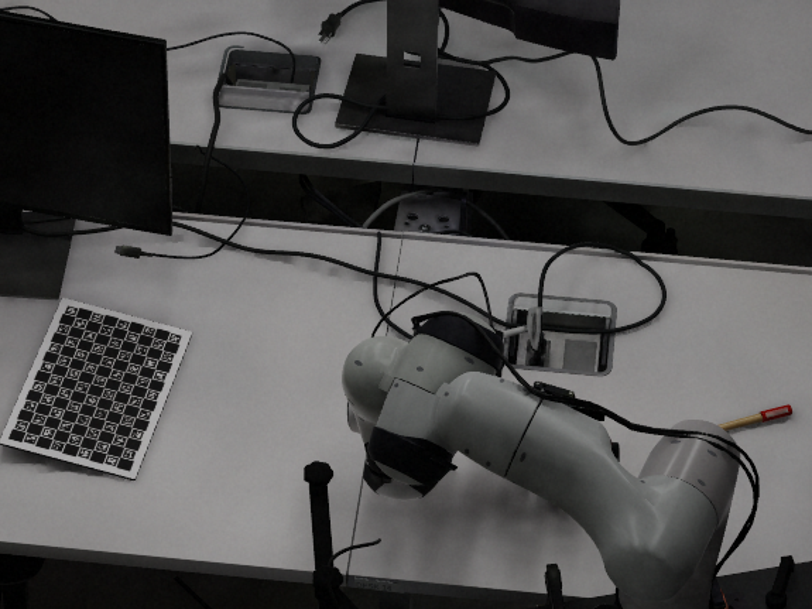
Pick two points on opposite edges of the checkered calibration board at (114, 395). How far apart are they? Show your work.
Real size ≈ 20.3 cm
Edge pixels: (32, 363), (160, 413)
Size in pixels = √((160 − 32)² + (413 − 363)²) = 137 px
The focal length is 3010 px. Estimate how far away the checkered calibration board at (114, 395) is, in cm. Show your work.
Depth = focal length × real size ÷ size in pixels = 3010 × 20.3 ÷ 137 = 446.0 cm
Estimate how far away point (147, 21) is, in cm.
495.8
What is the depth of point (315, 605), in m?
5.036
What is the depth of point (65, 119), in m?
4.307
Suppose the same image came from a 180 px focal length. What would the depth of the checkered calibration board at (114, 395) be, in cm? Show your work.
Depth = focal length × real size ÷ size in pixels = 180 × 20.3 ÷ 137 = 26.7 cm
